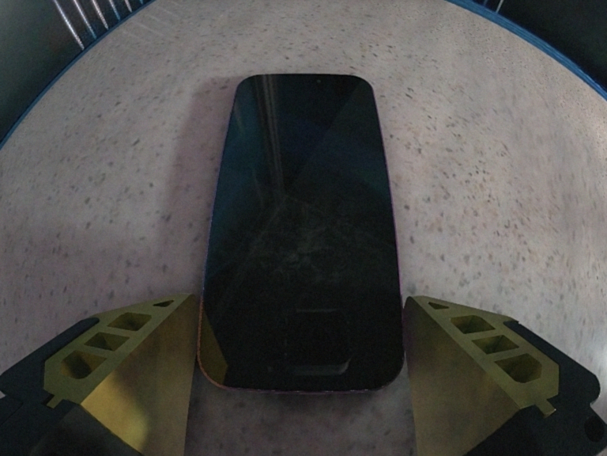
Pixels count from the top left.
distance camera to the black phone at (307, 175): 0.113 m
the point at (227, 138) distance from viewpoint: 0.121 m
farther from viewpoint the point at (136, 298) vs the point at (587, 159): The point at (587, 159)
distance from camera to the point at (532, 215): 0.117 m
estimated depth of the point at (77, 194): 0.122 m
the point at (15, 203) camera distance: 0.121 m
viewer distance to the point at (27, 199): 0.122 m
